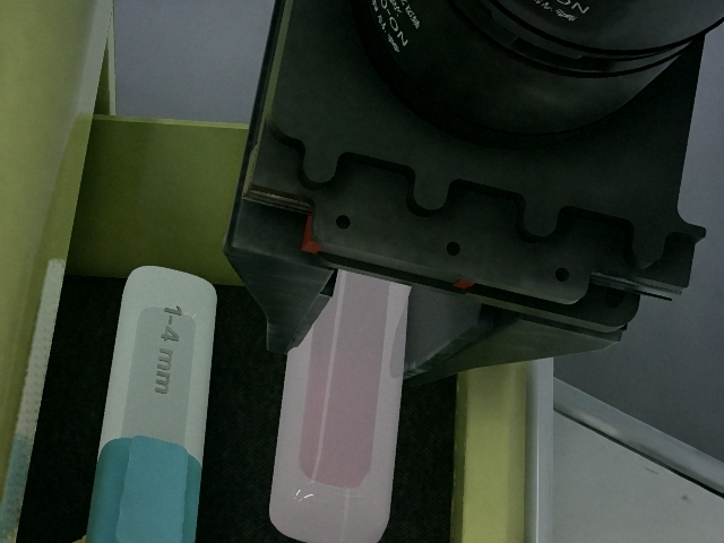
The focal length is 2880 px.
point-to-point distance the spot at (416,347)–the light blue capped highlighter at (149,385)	10.8 cm.
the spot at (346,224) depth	50.2 cm.
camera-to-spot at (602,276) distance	51.1 cm.
